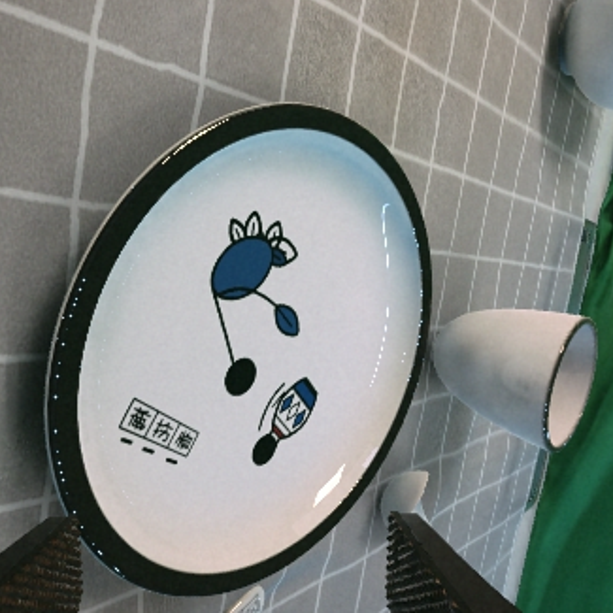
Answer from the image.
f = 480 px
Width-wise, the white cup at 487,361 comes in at 9.1 centimeters.
